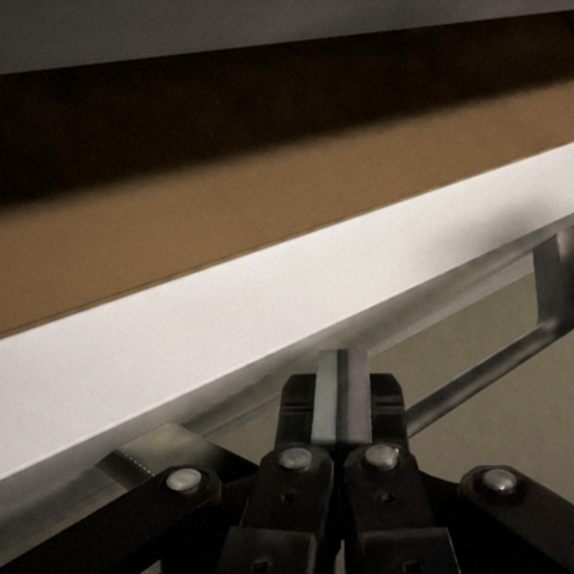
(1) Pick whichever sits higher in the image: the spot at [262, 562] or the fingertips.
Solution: the fingertips
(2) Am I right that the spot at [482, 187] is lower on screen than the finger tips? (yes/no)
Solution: no
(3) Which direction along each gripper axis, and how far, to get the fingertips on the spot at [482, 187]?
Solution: right by 1.3 inches, then up by 1.4 inches, then forward by 1.3 inches
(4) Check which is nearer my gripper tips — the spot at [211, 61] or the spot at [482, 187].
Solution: the spot at [482, 187]
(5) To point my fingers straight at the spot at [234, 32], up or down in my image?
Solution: up
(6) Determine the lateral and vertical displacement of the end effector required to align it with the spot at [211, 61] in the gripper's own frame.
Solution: left by 2.5 inches, then up by 1.0 inches
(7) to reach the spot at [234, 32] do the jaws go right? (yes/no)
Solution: no
